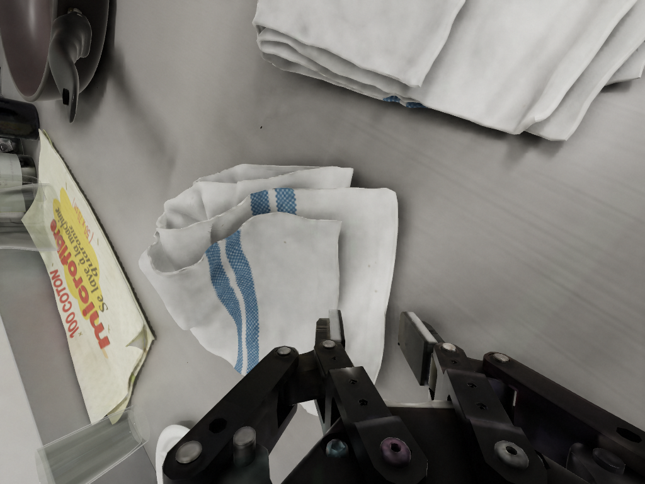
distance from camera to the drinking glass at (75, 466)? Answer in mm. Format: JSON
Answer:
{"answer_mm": 351}
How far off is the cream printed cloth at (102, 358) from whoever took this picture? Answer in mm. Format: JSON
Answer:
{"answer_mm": 490}
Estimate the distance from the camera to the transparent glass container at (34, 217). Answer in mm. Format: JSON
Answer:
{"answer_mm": 511}
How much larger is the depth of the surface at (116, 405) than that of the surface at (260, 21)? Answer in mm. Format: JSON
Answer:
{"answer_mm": 294}
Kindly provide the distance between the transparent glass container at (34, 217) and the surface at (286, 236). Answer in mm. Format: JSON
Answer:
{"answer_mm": 607}
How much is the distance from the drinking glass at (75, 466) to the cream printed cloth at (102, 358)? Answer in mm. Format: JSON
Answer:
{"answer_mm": 176}
